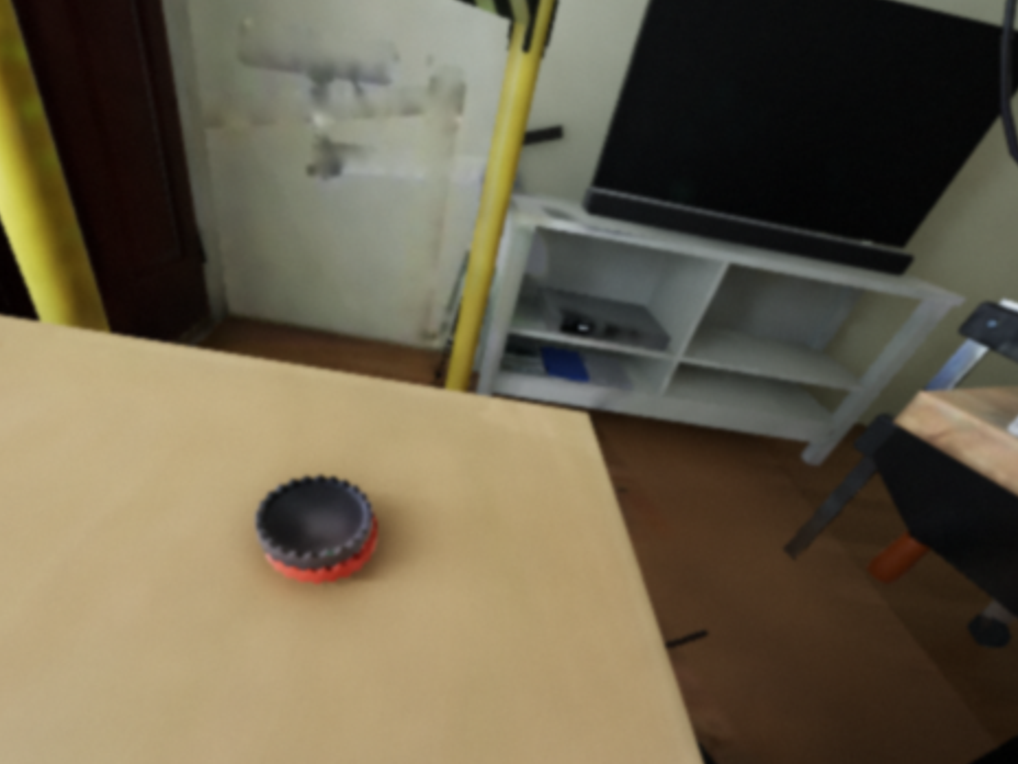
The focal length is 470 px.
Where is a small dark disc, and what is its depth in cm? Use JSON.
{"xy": [308, 512], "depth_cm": 13.6}
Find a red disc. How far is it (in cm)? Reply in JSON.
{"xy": [312, 574], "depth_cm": 12.6}
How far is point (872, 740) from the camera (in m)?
0.904
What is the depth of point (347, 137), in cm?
147.9
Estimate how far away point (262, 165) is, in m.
1.537
